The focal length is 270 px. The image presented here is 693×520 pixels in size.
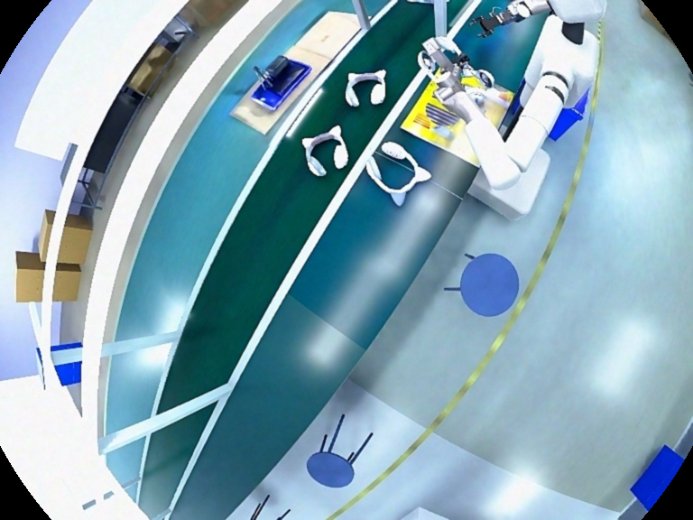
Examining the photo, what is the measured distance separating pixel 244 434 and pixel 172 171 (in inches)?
61.21

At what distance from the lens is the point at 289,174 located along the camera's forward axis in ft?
3.740

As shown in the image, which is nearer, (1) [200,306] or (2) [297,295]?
(2) [297,295]

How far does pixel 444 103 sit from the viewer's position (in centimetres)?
65.4

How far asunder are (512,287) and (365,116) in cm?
103.0

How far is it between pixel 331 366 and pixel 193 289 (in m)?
0.812

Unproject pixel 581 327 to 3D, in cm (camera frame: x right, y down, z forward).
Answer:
(163.4, 46.7, 134.2)

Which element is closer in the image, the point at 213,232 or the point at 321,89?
the point at 321,89

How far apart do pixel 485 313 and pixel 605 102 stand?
7.486 feet

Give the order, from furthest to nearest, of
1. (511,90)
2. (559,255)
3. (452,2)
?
(559,255), (452,2), (511,90)

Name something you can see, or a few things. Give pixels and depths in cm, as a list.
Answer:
- white headphones (392,148): 93.4 cm
- dark grey block (278,87): 113.0 cm
- beige board (328,31): 113.8 cm

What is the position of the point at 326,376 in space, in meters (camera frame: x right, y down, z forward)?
(-0.083, 0.476, 1.042)

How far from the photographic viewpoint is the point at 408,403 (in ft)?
5.365

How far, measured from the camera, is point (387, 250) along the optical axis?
1008 mm

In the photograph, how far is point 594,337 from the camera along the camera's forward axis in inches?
51.27

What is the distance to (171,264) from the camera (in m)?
1.306

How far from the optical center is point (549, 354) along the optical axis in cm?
139.9

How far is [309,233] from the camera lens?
1097 mm
